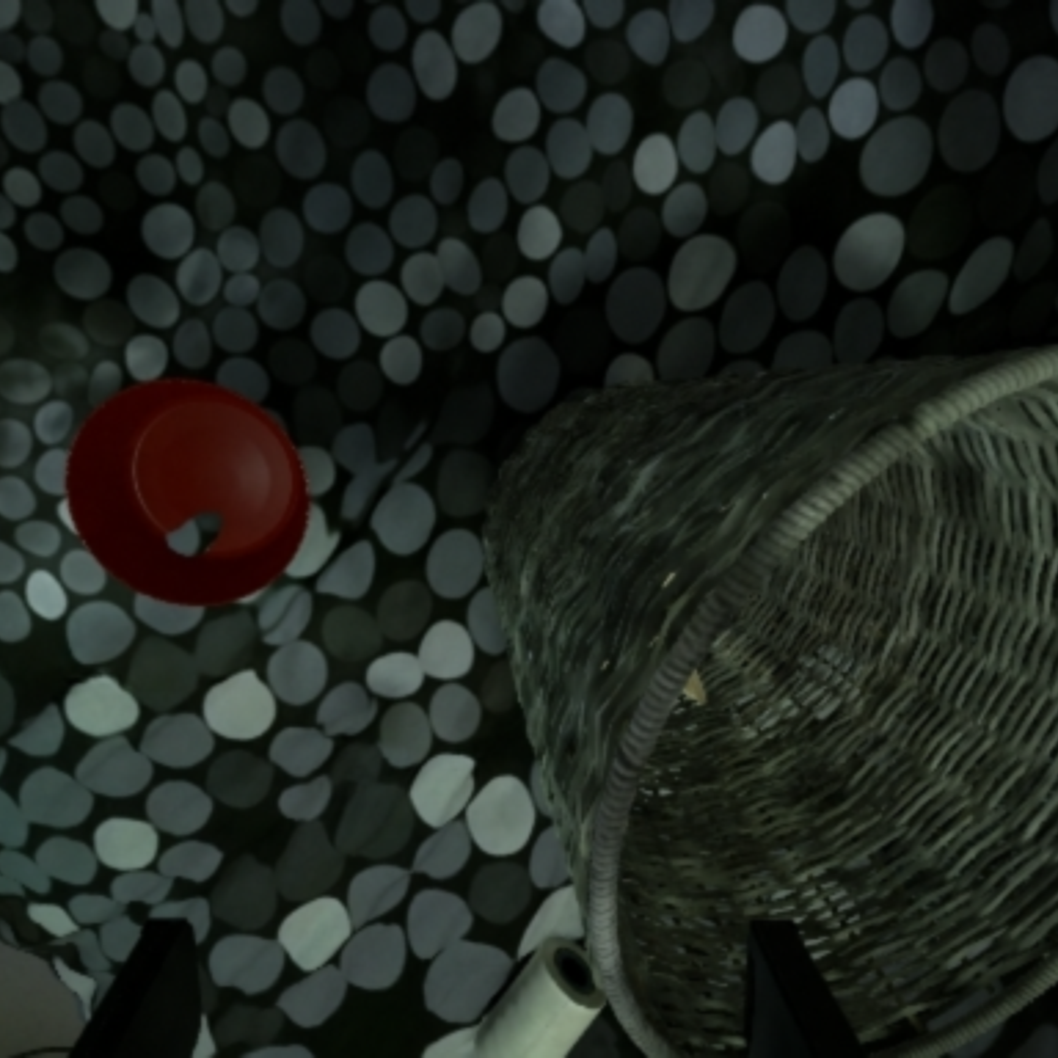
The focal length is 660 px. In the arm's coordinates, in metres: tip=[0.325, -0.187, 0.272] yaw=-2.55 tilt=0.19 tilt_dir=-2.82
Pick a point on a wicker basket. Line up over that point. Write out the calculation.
Wicker basket: pixel (577, 563)
Where the gripper would land: (385, 507)
Error right in the image ≈ 0.062 m
Error up in the image ≈ 0.020 m, ignoring height (the point only appears below the landing spot because of the viewpoint)
Image right, in the arm's axes = (cos(yaw), sin(yaw)) = (cos(-2.55), sin(-2.55)) = (-0.830, -0.558)
Image up, in the arm's axes = (-sin(yaw), cos(yaw)) = (0.558, -0.830)
Move = error right * image right + error up * image up = 0.062 * (-0.830, -0.558) + 0.020 * (0.558, -0.830) = (-0.040, -0.051) m
New position = tip + move = (0.325, -0.187) + (-0.040, -0.051) = (0.285, -0.238) m
Distance to move = sqrt((-0.040)^2 + (-0.051)^2) = 0.065 m
Lined up before the move (within 0.02 m)? 0.065 >= 0.02, so no
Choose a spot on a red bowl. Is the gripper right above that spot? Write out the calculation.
Red bowl: pixel (205, 433)
Where the gripper would land: (385, 507)
Error right in the image ≈ -0.099 m
Error up in the image ≈ 0.051 m
Image right, in the arm's axes = (cos(yaw), sin(yaw)) = (cos(-2.55), sin(-2.55)) = (-0.830, -0.558)
Image up, in the arm's axes = (-sin(yaw), cos(yaw)) = (0.558, -0.830)
Move = error right * image right + error up * image up = -0.099 * (-0.830, -0.558) + 0.051 * (0.558, -0.830) = (0.111, 0.013) m
New position = tip + move = (0.325, -0.187) + (0.111, 0.013) = (0.436, -0.174) m
Distance to move = sqrt(0.111^2 + 0.013^2) = 0.112 m
Lined up (within 0.02 m)? 0.112 >= 0.02, so no
